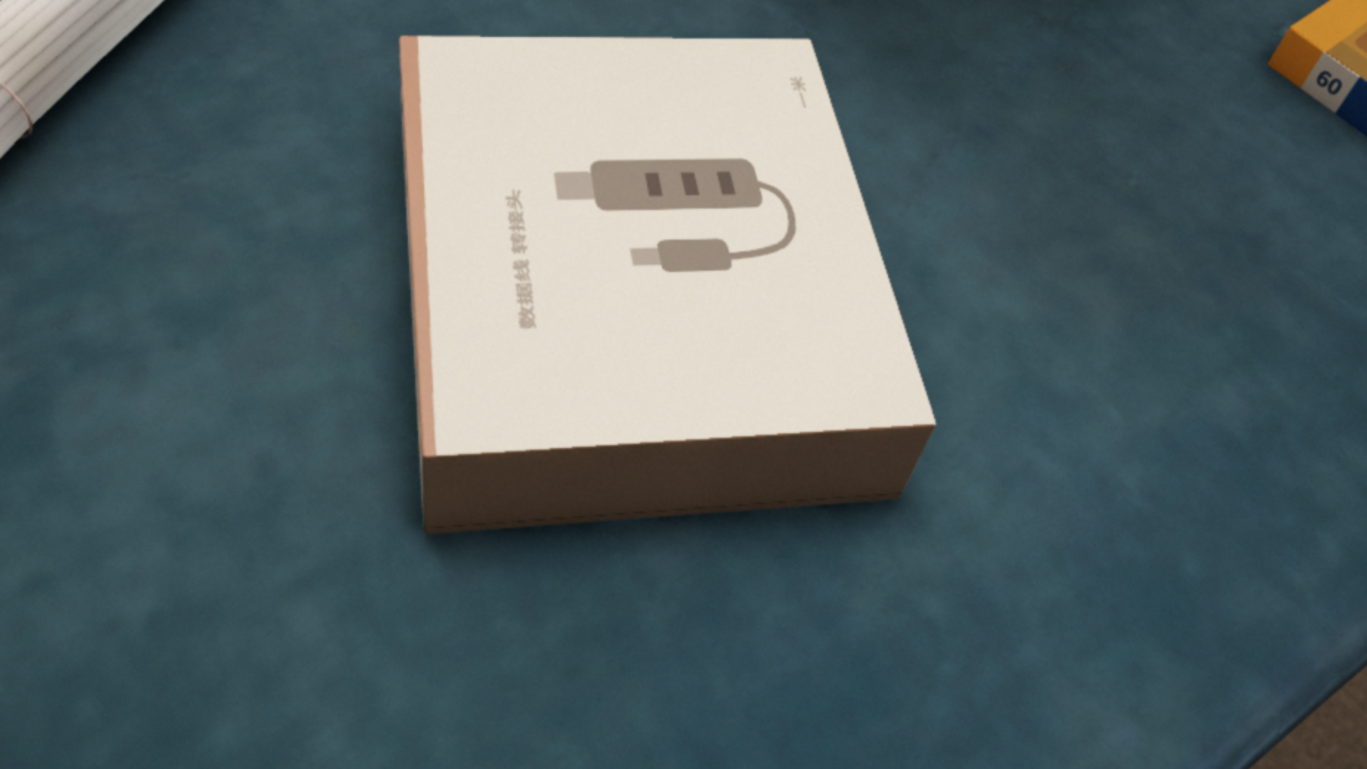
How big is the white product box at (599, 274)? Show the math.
Actual span ≈ 17.1 cm
Endpoints: (411, 285), (882, 260)
Span in pixels = √((882 − 411)² + (285 − 260)²) = 472 px
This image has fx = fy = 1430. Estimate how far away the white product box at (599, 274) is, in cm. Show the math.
Depth = focal length × actual span / span in pixels = 1430 × 17.1 / 472 = 51.8 cm
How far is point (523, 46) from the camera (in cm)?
56.9
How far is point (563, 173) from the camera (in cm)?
53.2
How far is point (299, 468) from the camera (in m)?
0.496
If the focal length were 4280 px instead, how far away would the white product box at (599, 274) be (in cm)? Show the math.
Depth = focal length × actual span / span in pixels = 4280 × 17.1 / 472 = 155.1 cm
